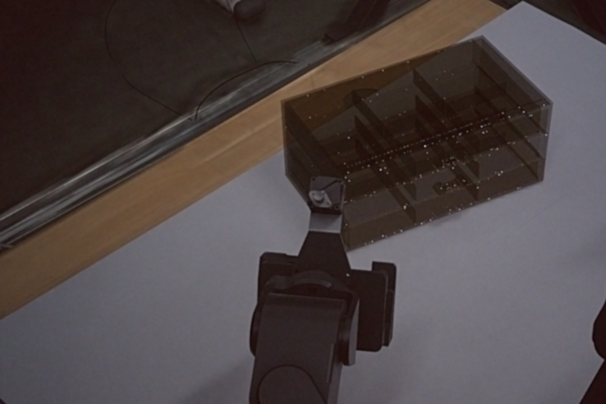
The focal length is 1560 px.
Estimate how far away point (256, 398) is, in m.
1.100
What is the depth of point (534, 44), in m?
1.799
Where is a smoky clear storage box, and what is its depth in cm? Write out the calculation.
Location: (414, 161)
Opposite edges: (291, 183), (550, 99)
Size in the image = sqrt((550 - 291)^2 + (183 - 99)^2) = 272 px
Actual size ≈ 27.6 cm
Distance from the camera = focal length * actual size / size in the image = 1560 * 27.6 / 272 = 158.3 cm
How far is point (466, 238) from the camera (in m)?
1.552
